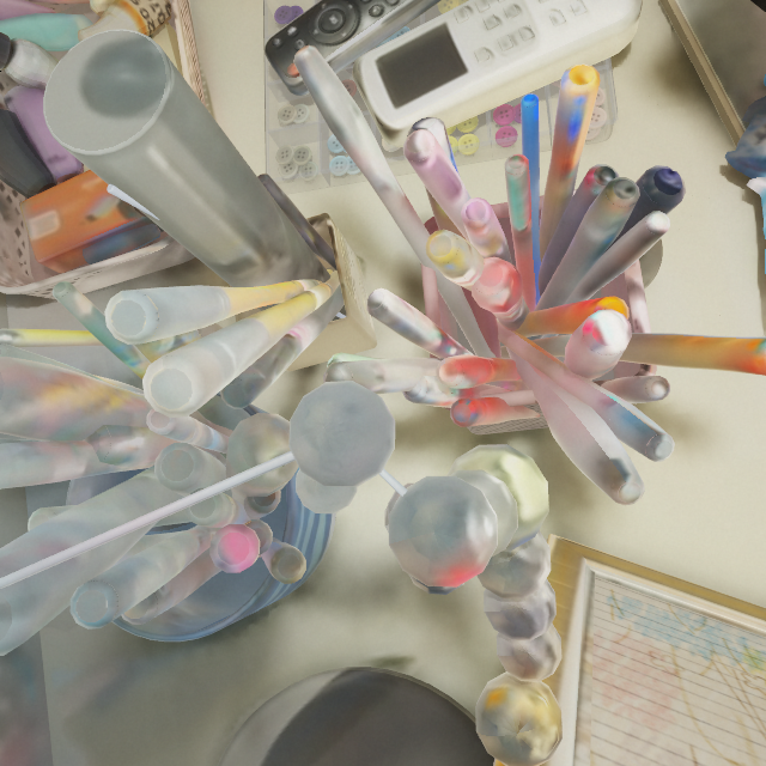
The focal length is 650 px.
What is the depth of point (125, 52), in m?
0.177
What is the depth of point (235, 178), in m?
0.214
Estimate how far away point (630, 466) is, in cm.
16.1
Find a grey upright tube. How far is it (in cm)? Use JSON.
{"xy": [140, 101], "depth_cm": 17.3}
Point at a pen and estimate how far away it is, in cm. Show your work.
Location: (589, 441)
Edge pixels: (554, 438), (592, 408)
Span in pixels = √((592 - 554)² + (438 - 408)²) = 48 px
Real span ≈ 1.4 cm
Depth = focal length × real span / span in pixels = 650 × 1.4 / 48 = 19.0 cm
